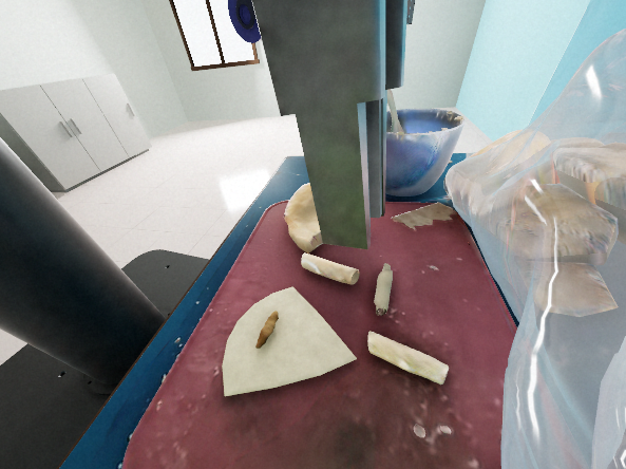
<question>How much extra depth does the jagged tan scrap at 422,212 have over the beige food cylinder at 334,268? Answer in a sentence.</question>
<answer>The depth gap between the beige food cylinder at 334,268 and the farther jagged tan scrap at 422,212 is 61 mm.</answer>
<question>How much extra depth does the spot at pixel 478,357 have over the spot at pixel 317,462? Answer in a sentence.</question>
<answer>The depth gap between the spot at pixel 317,462 and the farther spot at pixel 478,357 is 29 mm.</answer>
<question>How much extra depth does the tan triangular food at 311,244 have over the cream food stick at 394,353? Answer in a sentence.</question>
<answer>The depth gap between the cream food stick at 394,353 and the farther tan triangular food at 311,244 is 75 mm.</answer>
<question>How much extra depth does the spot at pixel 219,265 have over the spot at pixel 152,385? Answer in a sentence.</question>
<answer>The depth gap between the spot at pixel 152,385 and the farther spot at pixel 219,265 is 73 mm.</answer>
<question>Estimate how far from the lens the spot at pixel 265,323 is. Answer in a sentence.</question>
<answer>The photo places the spot at pixel 265,323 at a depth of 141 mm.</answer>
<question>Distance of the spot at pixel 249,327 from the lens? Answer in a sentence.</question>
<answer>The scene depth at the spot at pixel 249,327 is 144 mm.</answer>
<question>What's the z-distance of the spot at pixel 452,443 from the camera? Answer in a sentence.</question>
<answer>Seen from the camera, the spot at pixel 452,443 lies at a depth of 98 mm.</answer>
